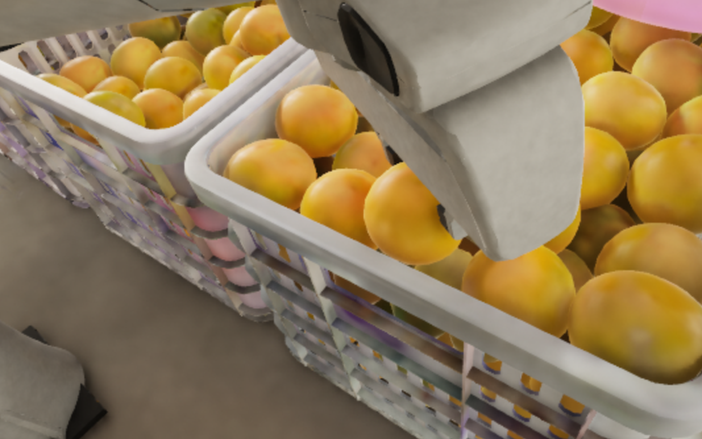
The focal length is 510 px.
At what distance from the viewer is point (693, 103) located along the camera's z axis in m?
0.35

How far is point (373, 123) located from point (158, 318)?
1.514ft

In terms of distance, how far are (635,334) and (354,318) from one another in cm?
20.0

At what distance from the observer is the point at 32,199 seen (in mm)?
802

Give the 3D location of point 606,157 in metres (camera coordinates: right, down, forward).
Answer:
(0.168, -0.040, 0.330)

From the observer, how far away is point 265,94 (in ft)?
1.32

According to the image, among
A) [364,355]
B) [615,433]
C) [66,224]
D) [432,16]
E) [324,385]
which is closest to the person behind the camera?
[432,16]

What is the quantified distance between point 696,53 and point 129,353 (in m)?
0.62

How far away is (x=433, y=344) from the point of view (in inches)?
12.85

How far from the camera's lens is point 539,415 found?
288mm

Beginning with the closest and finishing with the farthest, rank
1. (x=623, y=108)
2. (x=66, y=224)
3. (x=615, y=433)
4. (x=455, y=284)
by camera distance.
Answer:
1. (x=615, y=433)
2. (x=455, y=284)
3. (x=623, y=108)
4. (x=66, y=224)

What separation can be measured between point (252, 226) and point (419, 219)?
118mm

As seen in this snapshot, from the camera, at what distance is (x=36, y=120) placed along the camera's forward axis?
568mm

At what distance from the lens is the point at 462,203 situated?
0.20m

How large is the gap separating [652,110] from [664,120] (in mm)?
19

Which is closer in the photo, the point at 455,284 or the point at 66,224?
the point at 455,284

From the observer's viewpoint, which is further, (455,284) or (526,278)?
(455,284)

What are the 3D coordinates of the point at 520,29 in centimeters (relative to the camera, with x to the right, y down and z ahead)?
(4.8, -5.3, 14.3)

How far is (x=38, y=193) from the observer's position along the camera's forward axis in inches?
31.90

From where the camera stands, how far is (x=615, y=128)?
353mm

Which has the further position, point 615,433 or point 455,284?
point 455,284

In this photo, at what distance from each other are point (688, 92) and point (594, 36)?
0.295ft

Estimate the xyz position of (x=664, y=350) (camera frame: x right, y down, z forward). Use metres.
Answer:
(0.141, 0.059, 0.223)
